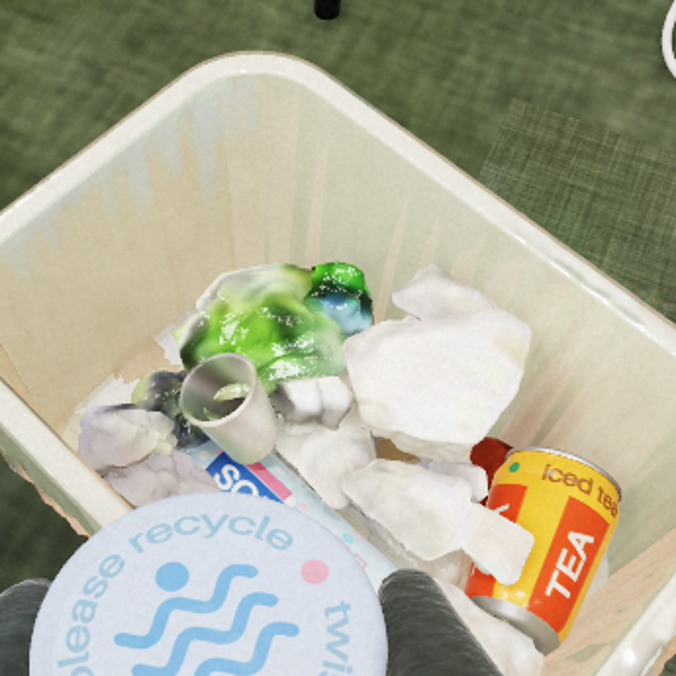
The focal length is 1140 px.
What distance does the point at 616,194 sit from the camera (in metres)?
0.982

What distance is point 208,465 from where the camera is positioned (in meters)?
0.583

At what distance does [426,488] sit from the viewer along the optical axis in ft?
1.823

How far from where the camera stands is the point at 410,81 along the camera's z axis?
1.032 metres

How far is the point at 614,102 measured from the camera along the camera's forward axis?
1.030 metres

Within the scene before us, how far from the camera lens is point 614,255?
3.128ft

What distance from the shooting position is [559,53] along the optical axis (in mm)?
1055

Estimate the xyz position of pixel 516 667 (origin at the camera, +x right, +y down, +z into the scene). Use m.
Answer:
(0.080, 0.149, 0.538)

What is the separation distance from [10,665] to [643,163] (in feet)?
3.150

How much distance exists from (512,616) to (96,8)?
0.748 metres

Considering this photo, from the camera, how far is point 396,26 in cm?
106.3

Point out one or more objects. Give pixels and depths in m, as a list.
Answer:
- crumpled green trash (240,332): 0.574 m
- crumpled white paper (402,396): 0.526 m
- crumpled tissue (338,469): 0.565 m

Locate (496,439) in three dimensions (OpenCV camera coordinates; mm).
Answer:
(87, 55, 644)
